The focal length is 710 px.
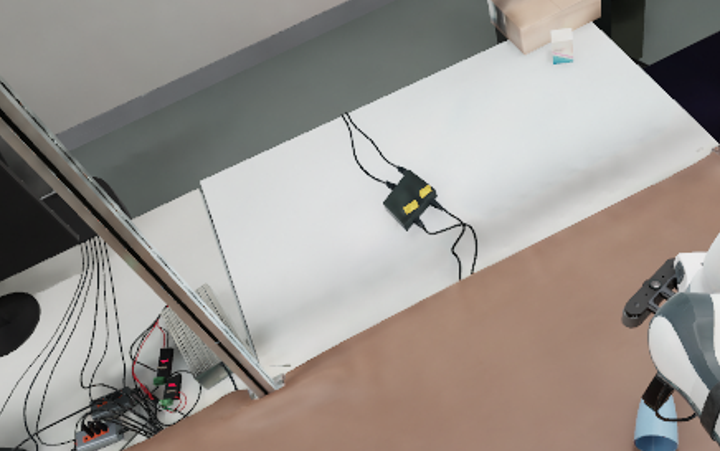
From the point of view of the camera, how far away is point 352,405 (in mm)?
1500

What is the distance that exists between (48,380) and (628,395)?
1372mm

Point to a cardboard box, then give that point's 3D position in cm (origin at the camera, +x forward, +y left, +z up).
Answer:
(542,10), at (201.0, -52.0, 60.4)

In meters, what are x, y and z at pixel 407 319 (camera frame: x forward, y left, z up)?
(1.596, -0.109, -0.216)

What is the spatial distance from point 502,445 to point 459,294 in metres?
0.38

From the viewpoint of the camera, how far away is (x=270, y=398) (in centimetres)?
155.0

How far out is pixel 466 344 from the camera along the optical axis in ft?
4.96

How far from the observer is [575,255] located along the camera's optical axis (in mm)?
1569

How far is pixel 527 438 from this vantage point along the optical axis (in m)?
1.34

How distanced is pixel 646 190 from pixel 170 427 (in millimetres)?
1221

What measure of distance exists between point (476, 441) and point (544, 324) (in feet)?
0.98

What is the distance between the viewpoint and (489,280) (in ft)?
5.23

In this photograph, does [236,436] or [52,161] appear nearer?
[52,161]

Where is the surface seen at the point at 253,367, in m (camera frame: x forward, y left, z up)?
(1.475, 0.217, -0.296)

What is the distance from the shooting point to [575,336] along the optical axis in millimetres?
1445

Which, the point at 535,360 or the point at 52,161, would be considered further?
the point at 535,360

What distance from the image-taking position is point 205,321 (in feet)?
4.36
